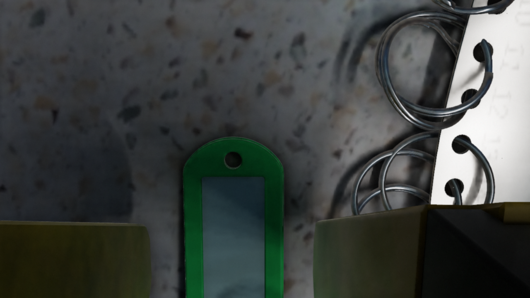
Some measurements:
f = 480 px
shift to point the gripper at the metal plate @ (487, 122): Right: 51 millimeters, then up: 24 millimeters
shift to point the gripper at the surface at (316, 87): Right: 17 millimeters, then up: 30 millimeters
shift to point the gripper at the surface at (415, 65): Right: 38 millimeters, then up: 35 millimeters
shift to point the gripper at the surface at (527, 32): Right: 58 millimeters, then up: 42 millimeters
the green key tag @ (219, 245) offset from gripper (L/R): Left: 4 millimeters
